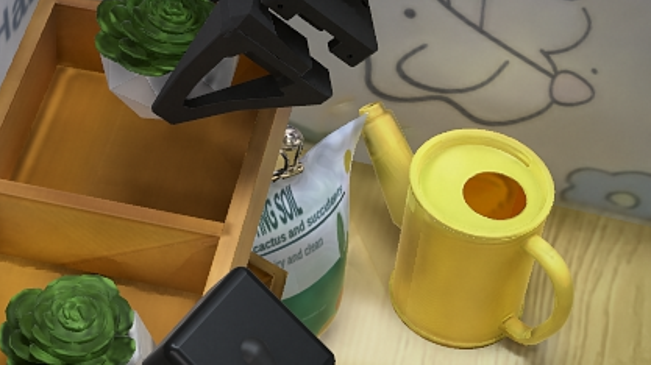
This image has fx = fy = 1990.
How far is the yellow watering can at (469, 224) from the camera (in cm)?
137.3
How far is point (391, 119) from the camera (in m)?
1.37
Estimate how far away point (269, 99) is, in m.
0.89
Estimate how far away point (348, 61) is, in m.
0.87
